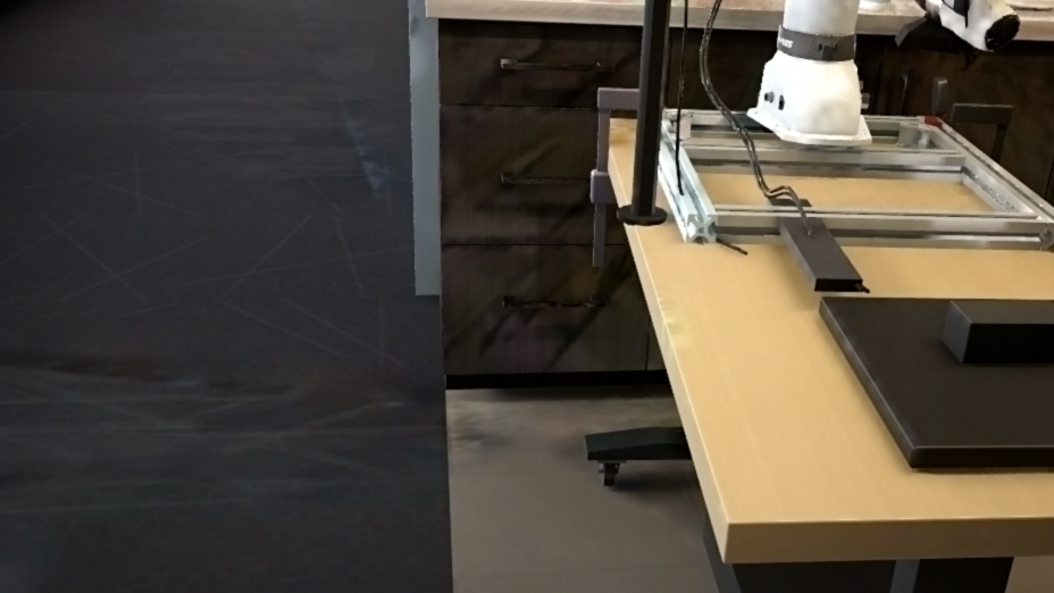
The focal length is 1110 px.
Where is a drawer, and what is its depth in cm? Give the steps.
Location: (502, 63)
Endpoints: (538, 105), (541, 23)
Apparent span = √((541 − 538)² + (105 − 23)²) = 82 px
Actual span ≈ 15.2 cm
Distance = focal length × actual span ÷ apparent span = 1110 × 15.2 ÷ 82 = 205.8 cm
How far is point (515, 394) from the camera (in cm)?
244.9
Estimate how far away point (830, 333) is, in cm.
116.1
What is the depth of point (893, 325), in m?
1.144
